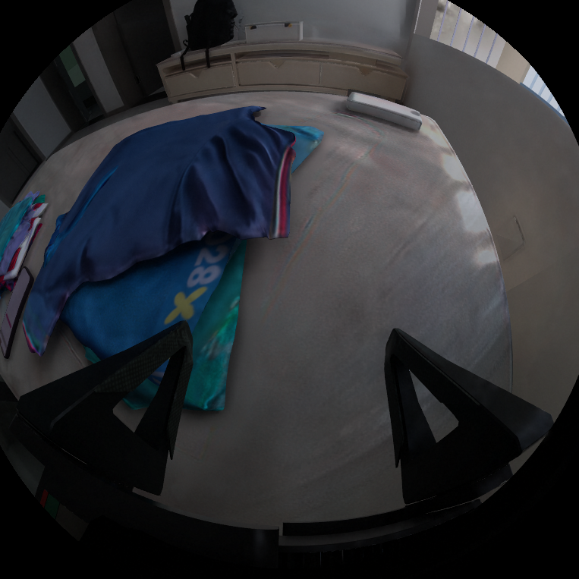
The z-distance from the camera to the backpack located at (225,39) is 83.1 cm.
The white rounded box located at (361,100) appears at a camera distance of 30.3 cm.
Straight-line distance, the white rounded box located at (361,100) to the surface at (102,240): 46.2 cm.
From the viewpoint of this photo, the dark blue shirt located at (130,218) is 18.3 cm away.
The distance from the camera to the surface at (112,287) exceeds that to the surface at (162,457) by 10.3 cm.
